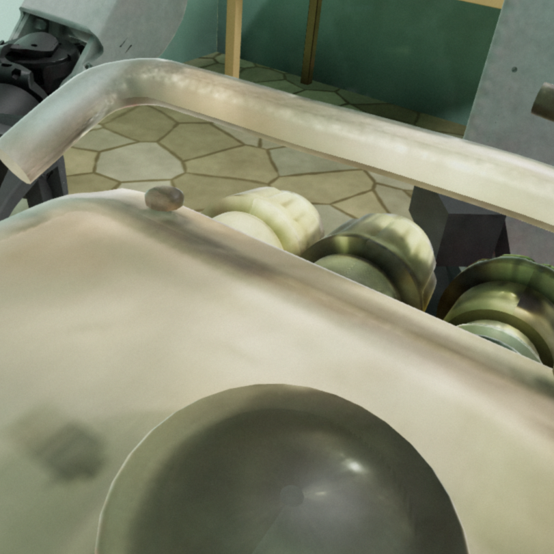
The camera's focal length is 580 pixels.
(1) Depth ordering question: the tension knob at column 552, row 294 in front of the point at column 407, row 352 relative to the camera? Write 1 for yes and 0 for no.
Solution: 0
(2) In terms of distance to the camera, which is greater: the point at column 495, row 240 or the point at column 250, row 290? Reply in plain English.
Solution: The point at column 495, row 240 is deeper.
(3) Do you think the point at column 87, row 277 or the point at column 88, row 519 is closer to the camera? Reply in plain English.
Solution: It looks like the point at column 88, row 519 is nearer.
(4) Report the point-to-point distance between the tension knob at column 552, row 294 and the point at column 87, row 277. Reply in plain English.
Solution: ~9.0 cm
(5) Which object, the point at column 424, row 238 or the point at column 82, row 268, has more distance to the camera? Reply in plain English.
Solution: The point at column 424, row 238 is further away.
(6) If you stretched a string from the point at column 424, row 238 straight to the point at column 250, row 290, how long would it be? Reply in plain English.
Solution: Just about 7.3 cm.
